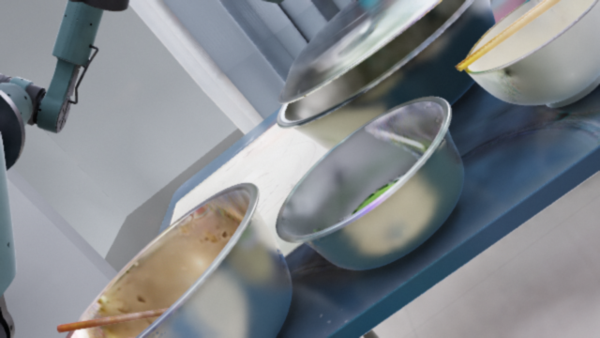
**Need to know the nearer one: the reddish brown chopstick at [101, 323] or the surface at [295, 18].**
the reddish brown chopstick at [101, 323]

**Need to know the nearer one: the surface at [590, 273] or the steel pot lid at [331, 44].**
the steel pot lid at [331, 44]

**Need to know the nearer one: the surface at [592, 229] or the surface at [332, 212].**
the surface at [332, 212]

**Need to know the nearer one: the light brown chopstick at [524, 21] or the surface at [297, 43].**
the light brown chopstick at [524, 21]

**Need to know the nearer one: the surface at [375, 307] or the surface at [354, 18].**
the surface at [375, 307]

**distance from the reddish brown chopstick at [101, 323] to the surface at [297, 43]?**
~218.5 cm

